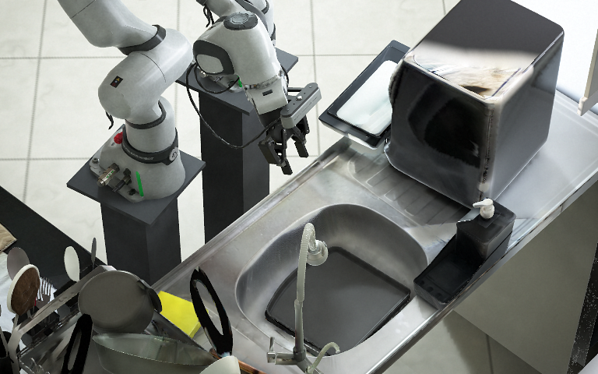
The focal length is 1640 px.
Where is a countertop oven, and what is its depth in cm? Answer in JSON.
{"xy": [444, 131], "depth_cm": 360.2}
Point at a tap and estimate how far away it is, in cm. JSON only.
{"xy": [317, 253], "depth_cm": 331.7}
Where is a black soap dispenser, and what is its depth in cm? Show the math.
Pixel: (471, 230)
Opposite edges: (457, 256), (503, 205)
Size in the image = √((503 - 457)² + (256 - 205)²) = 69 px
True size ≈ 15.4 cm
Distance = focal length · true size / size in the image = 1640 · 15.4 / 69 = 366.0 cm
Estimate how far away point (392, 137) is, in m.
3.741
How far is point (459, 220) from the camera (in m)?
3.580
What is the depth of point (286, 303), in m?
3.707
